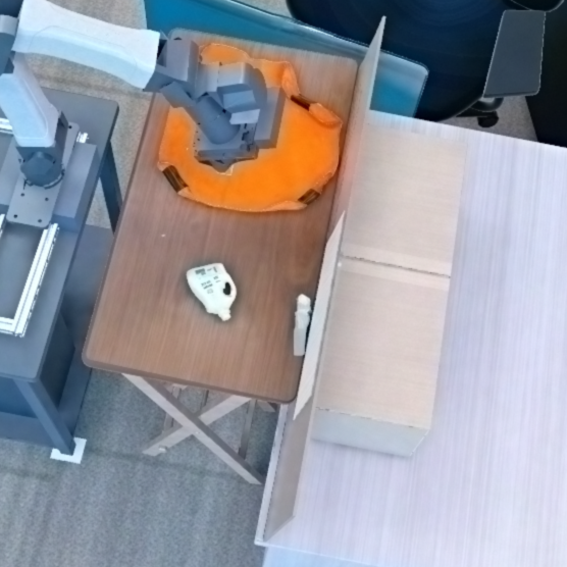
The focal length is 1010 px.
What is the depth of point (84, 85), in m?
2.63
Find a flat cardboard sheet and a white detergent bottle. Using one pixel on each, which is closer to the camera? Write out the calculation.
Flat cardboard sheet: pixel (293, 483), depth ≈ 139.1 cm
White detergent bottle: pixel (213, 296), depth ≈ 158.0 cm
Comparison: 139.1 < 158.0
Closer: flat cardboard sheet
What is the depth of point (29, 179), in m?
1.65
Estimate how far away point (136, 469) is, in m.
2.25
